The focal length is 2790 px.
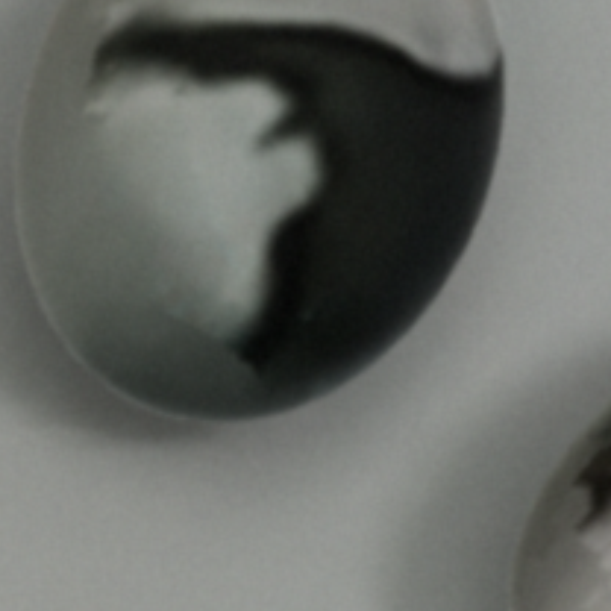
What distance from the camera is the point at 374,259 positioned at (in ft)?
0.926

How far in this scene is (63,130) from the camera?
0.284 metres

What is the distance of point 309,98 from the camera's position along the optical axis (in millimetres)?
279

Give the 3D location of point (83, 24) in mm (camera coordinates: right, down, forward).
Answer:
(-23, -29, 288)

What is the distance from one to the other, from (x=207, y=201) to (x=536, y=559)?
0.048 metres

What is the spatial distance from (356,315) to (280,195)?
0.62 inches

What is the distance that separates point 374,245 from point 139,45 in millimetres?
31

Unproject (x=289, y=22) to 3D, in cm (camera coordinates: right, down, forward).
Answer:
(-0.2, -2.9, 28.1)

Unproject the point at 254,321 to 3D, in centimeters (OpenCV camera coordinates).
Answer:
(-0.5, 0.2, 27.9)

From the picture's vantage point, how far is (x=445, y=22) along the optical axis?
291mm

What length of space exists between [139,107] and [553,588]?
0.207 feet

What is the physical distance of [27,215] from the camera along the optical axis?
0.288 m

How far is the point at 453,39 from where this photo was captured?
291 millimetres

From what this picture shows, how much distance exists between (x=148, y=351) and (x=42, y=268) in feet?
0.049

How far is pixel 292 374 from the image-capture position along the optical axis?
28.4 centimetres

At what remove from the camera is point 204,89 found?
278 mm

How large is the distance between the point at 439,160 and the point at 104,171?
3.5 cm

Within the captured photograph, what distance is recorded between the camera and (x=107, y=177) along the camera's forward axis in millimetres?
279
